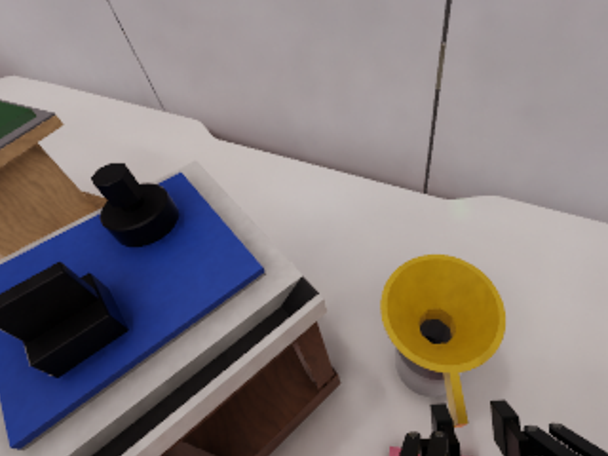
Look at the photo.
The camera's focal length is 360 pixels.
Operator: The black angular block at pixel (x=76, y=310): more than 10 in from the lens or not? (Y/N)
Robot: N.
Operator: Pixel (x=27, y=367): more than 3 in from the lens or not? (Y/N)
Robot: Y.
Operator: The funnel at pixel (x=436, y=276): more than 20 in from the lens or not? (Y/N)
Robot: N.
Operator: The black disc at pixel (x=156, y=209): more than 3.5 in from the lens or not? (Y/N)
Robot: Y.
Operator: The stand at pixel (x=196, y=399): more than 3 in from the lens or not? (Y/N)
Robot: Y.
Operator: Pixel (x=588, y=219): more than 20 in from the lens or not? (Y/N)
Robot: N.
